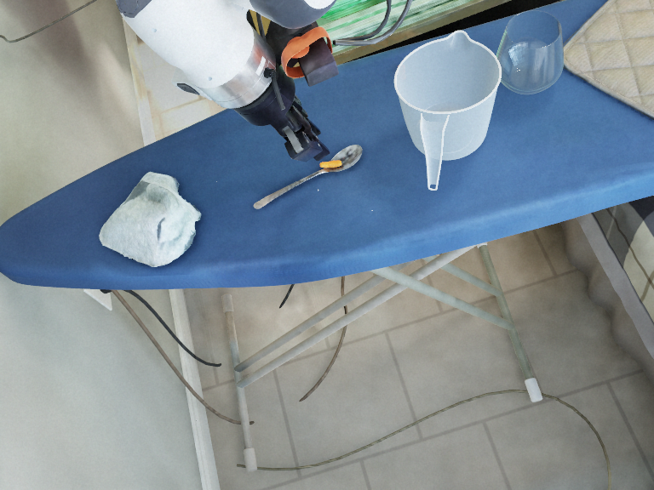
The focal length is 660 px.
Operator: Checking: how far is the translucent measuring cup at pixel [456, 112] from my camera right now? Round it.
Robot: Depth: 82 centimetres.
Operator: What is the depth value of the silver spoon at pixel [348, 156]? Round it.
Robot: Looks like 95 centimetres.
Operator: gripper aperture needed for the translucent measuring cup at pixel [456, 112]? Round it.
Robot: Around 12 centimetres, I'd say.
